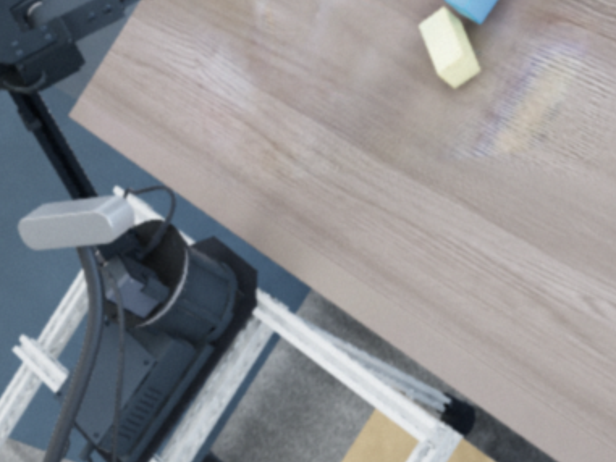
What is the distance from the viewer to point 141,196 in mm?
2039

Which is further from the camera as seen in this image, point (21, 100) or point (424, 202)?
point (424, 202)

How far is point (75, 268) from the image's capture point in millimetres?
2021

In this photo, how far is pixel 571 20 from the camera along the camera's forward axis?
1299mm

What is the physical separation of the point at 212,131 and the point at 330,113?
0.146 meters

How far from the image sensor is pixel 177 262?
1367 mm

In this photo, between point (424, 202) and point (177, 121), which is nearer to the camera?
point (424, 202)

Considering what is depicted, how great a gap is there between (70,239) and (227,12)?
57.6 centimetres

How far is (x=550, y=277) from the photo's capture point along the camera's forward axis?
3.996ft

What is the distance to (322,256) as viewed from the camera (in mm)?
1372

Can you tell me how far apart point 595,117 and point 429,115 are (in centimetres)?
16.4

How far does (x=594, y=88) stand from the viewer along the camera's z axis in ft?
4.130

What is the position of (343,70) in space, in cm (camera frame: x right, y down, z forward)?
(3.3, -14.8, 144.2)

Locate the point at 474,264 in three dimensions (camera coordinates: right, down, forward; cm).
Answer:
(13.4, 2.7, 126.7)

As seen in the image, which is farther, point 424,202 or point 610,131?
point 424,202

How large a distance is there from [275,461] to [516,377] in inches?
43.89

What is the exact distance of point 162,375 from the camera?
1.397 m

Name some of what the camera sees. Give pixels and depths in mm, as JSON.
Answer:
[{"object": "yellow cuboid", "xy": [453, 58], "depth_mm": 1324}]
